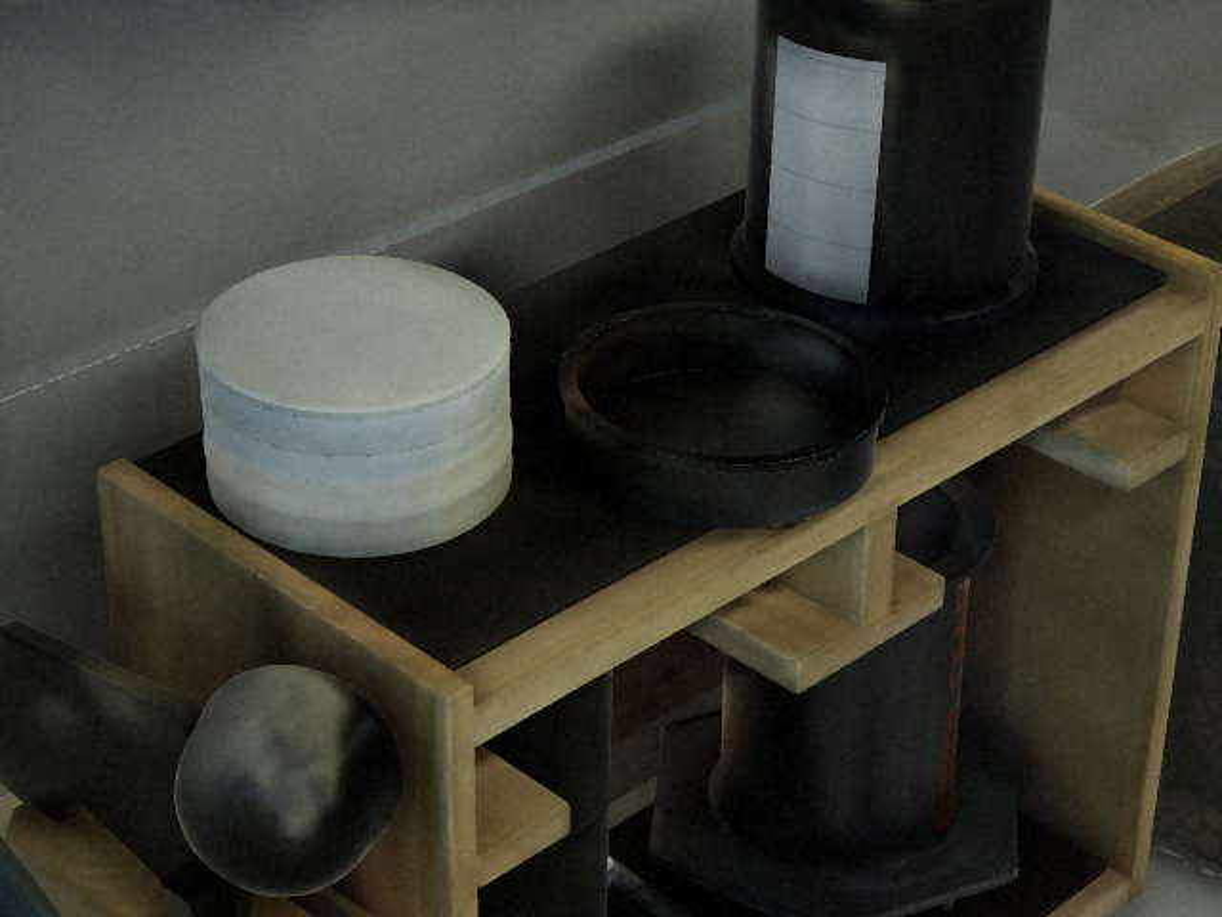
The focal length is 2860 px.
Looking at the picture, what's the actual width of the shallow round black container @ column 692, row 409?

68 mm.

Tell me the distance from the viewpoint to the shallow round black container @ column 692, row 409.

636 mm.

